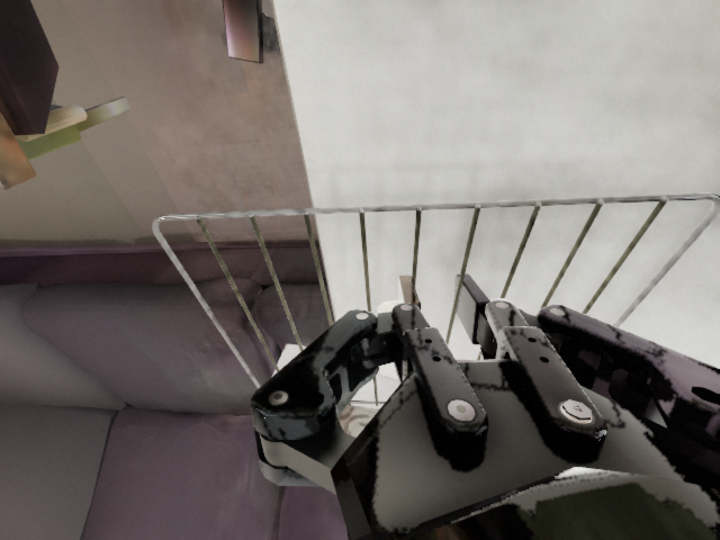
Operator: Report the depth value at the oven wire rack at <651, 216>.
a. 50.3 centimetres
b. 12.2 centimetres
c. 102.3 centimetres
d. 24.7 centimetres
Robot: b.
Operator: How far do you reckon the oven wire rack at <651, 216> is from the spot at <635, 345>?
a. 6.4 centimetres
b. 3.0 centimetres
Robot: a.
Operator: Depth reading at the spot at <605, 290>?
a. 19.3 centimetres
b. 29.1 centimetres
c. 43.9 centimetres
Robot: a.
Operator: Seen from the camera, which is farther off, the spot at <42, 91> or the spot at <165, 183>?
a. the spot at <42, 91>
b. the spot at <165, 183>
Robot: b.
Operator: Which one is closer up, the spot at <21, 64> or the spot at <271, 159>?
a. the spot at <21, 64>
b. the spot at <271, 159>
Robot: a.
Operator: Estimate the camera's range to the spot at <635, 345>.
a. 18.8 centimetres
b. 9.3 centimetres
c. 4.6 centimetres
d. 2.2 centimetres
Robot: b.
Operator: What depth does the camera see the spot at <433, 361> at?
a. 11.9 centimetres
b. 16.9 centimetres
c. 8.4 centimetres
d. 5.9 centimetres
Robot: c.
